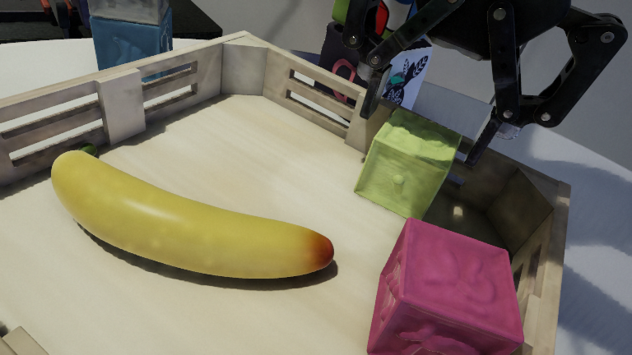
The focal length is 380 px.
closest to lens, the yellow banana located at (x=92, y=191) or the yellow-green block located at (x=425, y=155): yellow banana
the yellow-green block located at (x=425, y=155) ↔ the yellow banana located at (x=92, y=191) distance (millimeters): 197
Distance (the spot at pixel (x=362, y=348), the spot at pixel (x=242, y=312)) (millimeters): 65
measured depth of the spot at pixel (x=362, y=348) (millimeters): 197
